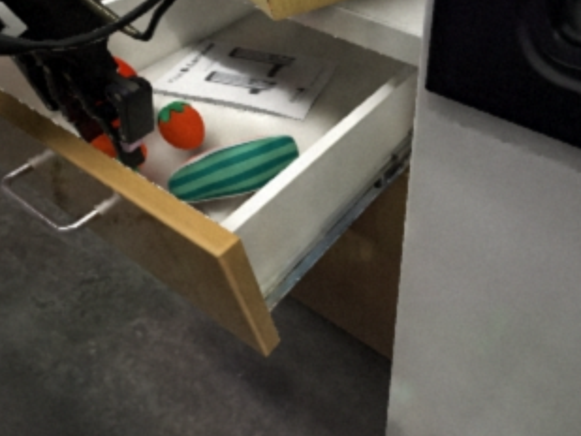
Between the paper sheet at (279, 72) and the red plush toy at (177, 117), the one that lies farther from the camera is the paper sheet.
In camera coordinates, pixel (399, 318) has a depth of 35.4 cm.
In camera coordinates, pixel (397, 34) has a depth of 36.4 cm.
The camera is separated from pixel (57, 70) by 42.2 cm.
Pixel (324, 388) lies at roughly 104.9 cm from the camera.
Looking through the camera, pixel (311, 420) is about 101.0 cm away.
Straight-line distance, the red plush toy at (177, 117) to the paper sheet at (279, 72): 18.3 cm.
